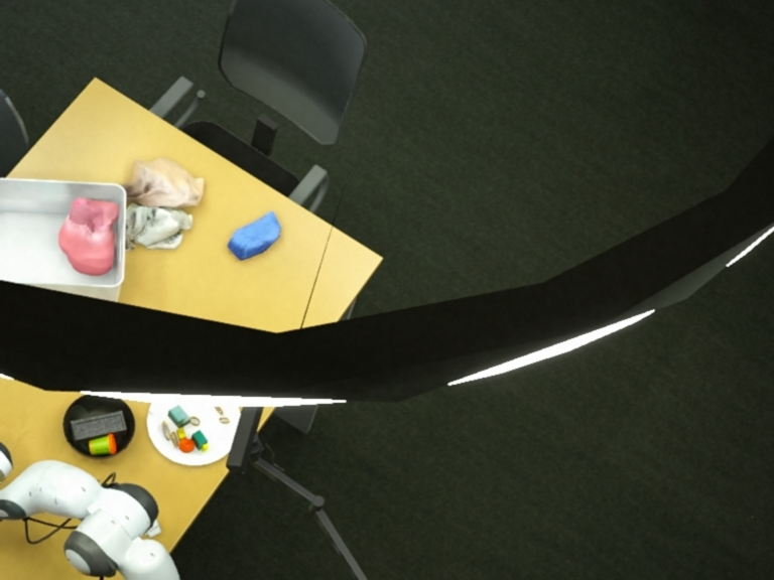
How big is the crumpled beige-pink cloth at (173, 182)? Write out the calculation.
Actual size ≈ 19.6 cm
Endpoints: (128, 181), (203, 184)
Size in pixels = √((203 − 128)² + (184 − 181)²) = 75 px
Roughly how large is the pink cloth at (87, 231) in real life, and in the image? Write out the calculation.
Actual size ≈ 19.3 cm
Endpoints: (82, 273), (91, 200)
Size in pixels = √((91 − 82)² + (273 − 200)²) = 74 px
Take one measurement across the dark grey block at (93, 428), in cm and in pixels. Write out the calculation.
Actual size ≈ 12.8 cm
Endpoints: (71, 433), (124, 422)
Size in pixels = √((124 − 71)² + (433 − 422)²) = 54 px
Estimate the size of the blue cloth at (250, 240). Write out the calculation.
Actual size ≈ 15.0 cm
Endpoints: (230, 251), (280, 225)
Size in pixels = √((280 − 230)² + (251 − 225)²) = 56 px
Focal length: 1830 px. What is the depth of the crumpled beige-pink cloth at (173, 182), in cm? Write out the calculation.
Distance = focal length × actual size / size in pixels = 1830 × 19.6 / 75 = 478.2 cm
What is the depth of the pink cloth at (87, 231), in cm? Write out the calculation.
Distance = focal length × actual size / size in pixels = 1830 × 19.3 / 74 = 477.3 cm
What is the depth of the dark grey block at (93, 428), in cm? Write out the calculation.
Distance = focal length × actual size / size in pixels = 1830 × 12.8 / 54 = 433.8 cm
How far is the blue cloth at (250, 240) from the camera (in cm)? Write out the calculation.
Distance = focal length × actual size / size in pixels = 1830 × 15.0 / 56 = 490.2 cm
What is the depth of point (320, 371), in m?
2.504
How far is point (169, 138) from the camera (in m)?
4.823
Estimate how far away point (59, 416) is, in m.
4.411
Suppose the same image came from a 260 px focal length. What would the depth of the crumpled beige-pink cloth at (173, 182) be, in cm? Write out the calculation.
Distance = focal length × actual size / size in pixels = 260 × 19.6 / 75 = 67.9 cm
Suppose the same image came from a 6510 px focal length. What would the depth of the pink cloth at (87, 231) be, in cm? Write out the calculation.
Distance = focal length × actual size / size in pixels = 6510 × 19.3 / 74 = 1697.9 cm
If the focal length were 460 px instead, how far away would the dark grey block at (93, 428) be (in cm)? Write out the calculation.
Distance = focal length × actual size / size in pixels = 460 × 12.8 / 54 = 109.0 cm
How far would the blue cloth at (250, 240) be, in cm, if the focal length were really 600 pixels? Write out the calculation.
Distance = focal length × actual size / size in pixels = 600 × 15.0 / 56 = 160.7 cm
